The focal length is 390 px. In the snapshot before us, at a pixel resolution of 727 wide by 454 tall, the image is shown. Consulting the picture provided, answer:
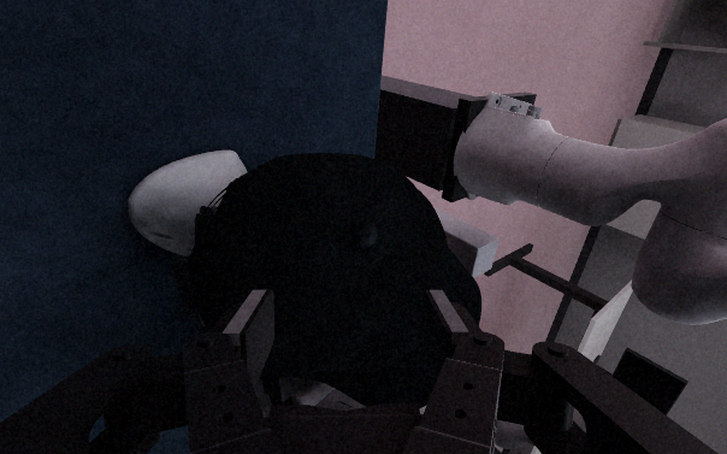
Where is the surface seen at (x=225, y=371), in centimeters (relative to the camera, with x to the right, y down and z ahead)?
(-2.9, 3.0, 8.3)

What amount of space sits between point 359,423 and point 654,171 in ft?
1.70

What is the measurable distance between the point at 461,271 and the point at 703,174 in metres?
0.29

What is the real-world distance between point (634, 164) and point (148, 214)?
543 millimetres

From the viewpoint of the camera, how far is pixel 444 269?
0.26 m

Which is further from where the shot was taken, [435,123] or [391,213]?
[435,123]

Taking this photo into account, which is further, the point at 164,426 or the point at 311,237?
the point at 311,237

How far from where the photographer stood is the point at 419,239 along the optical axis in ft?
0.81

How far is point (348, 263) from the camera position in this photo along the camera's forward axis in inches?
9.04

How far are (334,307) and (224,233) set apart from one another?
0.09 metres

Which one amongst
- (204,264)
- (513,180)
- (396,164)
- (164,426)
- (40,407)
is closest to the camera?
(40,407)

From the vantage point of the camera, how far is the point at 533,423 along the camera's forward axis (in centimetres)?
10.1

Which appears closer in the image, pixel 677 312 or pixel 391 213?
pixel 391 213

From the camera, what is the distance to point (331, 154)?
0.913 feet

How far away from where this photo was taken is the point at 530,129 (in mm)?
576

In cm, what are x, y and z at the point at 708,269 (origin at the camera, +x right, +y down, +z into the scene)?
(36.7, 4.5, 41.0)

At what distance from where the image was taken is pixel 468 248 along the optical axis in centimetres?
81.5

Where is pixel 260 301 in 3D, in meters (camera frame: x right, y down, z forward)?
(-0.035, 0.025, 0.134)

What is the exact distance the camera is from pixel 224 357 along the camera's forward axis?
0.321 feet

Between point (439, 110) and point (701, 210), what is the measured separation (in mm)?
365

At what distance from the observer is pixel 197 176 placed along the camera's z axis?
369 mm

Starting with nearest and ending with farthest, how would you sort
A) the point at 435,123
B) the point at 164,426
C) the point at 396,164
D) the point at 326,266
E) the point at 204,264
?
the point at 164,426 → the point at 326,266 → the point at 204,264 → the point at 435,123 → the point at 396,164
